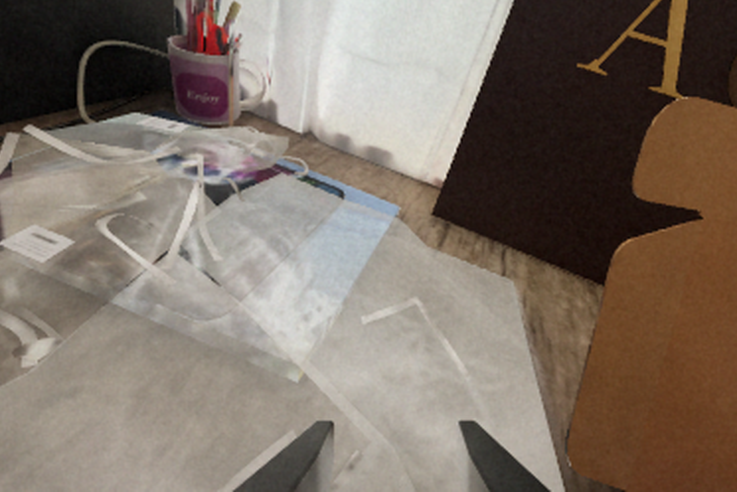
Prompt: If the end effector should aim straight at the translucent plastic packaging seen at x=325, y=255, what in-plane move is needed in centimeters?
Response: left 6.4 cm, up 1.3 cm

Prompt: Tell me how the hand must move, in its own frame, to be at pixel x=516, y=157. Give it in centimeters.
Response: right 12.9 cm, up 10.8 cm, forward 30.4 cm

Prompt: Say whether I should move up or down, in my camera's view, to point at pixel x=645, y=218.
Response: up

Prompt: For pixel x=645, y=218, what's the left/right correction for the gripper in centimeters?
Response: right 26.2 cm

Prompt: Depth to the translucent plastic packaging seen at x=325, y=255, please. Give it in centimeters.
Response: 27.9 cm

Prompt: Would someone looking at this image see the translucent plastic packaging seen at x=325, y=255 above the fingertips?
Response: yes

